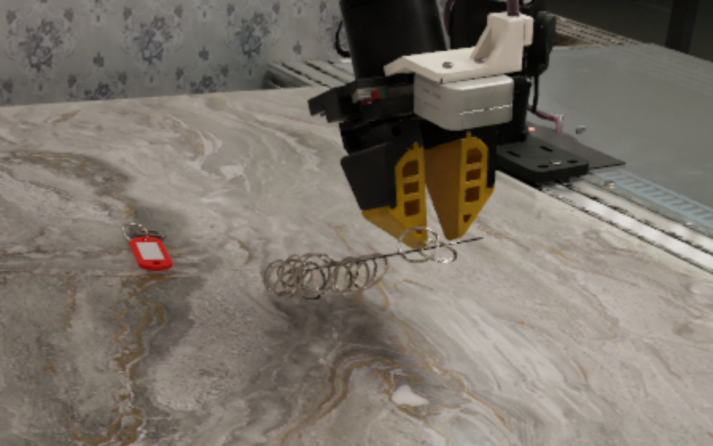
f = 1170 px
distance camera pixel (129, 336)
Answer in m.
0.662 m
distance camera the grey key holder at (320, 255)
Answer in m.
0.662 m
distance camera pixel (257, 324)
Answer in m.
0.691 m
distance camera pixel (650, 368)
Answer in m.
0.683 m
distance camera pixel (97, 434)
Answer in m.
0.568 m
